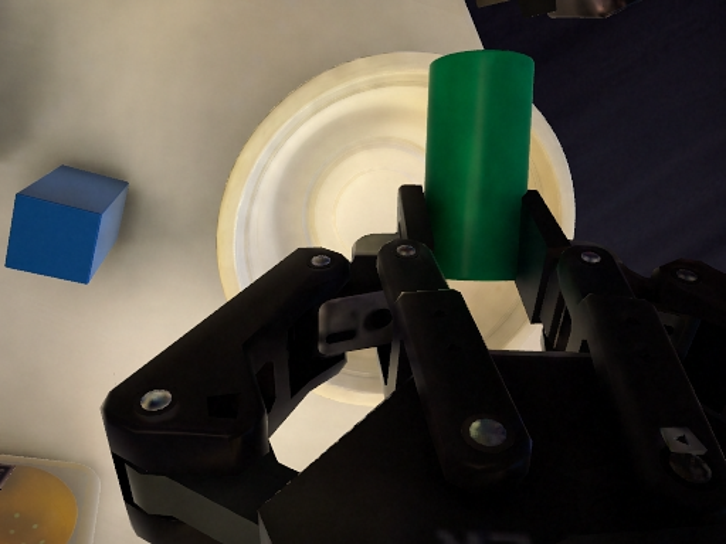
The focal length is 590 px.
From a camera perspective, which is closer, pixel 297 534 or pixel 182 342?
pixel 297 534

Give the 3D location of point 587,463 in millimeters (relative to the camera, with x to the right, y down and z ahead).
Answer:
(31, 26, 81)

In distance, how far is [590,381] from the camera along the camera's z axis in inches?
3.81

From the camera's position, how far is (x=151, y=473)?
0.084 m

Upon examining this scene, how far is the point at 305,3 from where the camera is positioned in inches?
10.37

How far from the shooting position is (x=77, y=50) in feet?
0.829

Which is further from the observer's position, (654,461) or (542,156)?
(542,156)

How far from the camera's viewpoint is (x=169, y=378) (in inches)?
3.51

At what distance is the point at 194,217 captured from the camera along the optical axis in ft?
0.939

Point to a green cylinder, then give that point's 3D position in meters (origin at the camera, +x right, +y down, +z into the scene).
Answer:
[471,102], at (0.028, -0.044, 0.153)

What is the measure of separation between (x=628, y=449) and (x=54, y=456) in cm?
32.0

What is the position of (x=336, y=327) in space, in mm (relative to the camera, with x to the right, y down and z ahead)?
(-6, 12, 125)

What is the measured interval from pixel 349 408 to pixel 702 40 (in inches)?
44.03

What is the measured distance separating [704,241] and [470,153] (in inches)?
51.31

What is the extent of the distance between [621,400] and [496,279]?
75mm

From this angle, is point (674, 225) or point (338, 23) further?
point (674, 225)

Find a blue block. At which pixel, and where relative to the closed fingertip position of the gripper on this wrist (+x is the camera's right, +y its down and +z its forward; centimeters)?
(60,218), offset (-14.1, -0.3, 4.6)

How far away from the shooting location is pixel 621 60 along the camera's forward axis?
1.082 m

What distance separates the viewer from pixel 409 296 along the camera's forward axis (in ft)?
0.340
